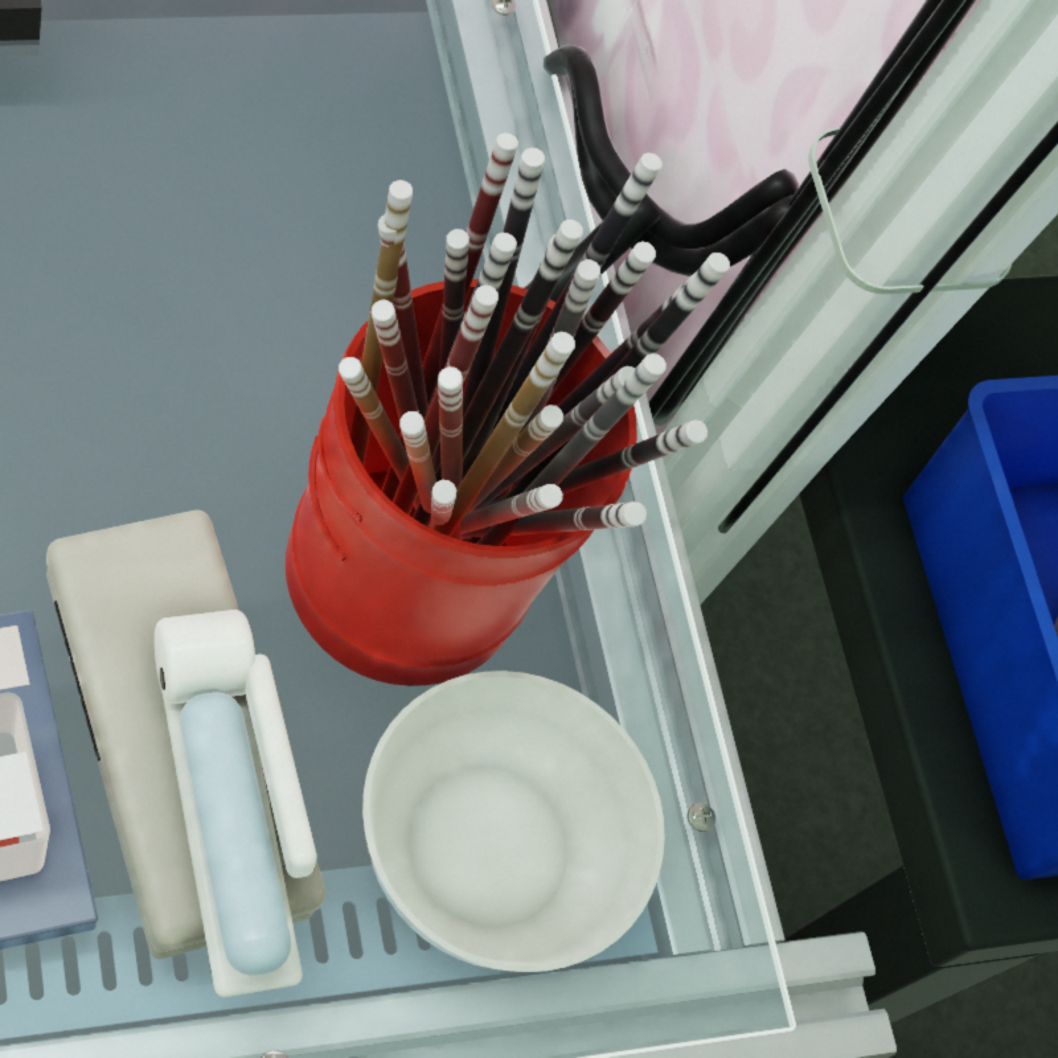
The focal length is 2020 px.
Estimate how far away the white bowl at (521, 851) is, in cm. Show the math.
Actual size ≈ 9.3 cm
Edges: (497, 670), (530, 972)
Apparent size = √((530 - 497)² + (972 - 670)²) = 304 px
Depth = focal length × actual size / apparent size = 2020 × 9.3 / 304 = 61.8 cm
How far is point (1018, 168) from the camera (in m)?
0.55
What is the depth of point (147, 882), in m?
0.59
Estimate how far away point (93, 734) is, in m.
0.62
